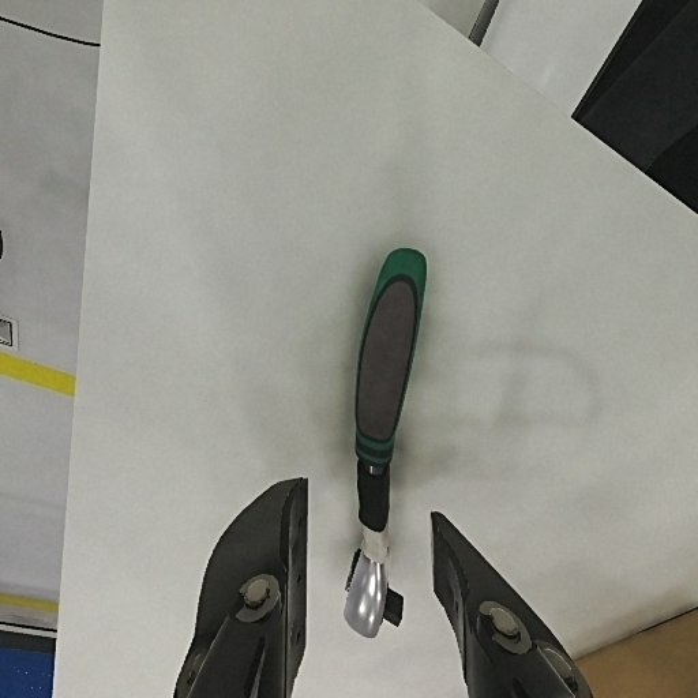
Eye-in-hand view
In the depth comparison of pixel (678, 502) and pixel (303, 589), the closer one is pixel (303, 589).
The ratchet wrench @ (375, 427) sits 77 mm from the camera.
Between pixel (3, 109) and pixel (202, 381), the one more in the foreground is pixel (202, 381).
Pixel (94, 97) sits 522 mm from the camera.
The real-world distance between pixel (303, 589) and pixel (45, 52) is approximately 1162 mm.
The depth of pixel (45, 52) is 495 mm.
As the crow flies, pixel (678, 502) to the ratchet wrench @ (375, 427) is 224 mm.
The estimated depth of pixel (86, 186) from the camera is 579 mm.
